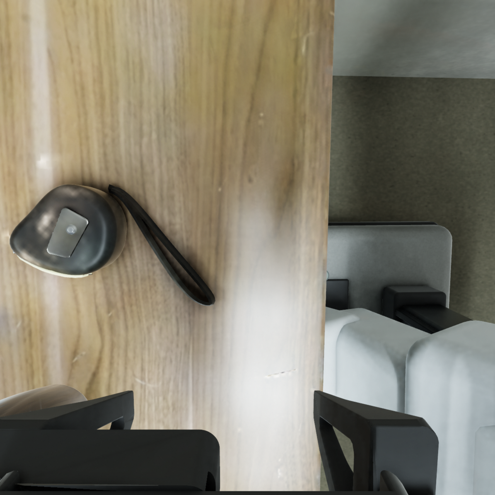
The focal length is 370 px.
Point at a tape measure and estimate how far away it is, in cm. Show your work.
Pixel: (48, 235)
Opposite edges: (40, 270), (110, 195)
Span in pixels = sqrt((110 - 40)^2 + (270 - 195)^2) = 103 px
Physical span ≈ 7.1 cm
Distance from the camera = focal length * physical span / span in pixels = 370 * 7.1 / 103 = 25.5 cm
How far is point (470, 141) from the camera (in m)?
1.152
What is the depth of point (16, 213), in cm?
28.8
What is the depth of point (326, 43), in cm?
28.1
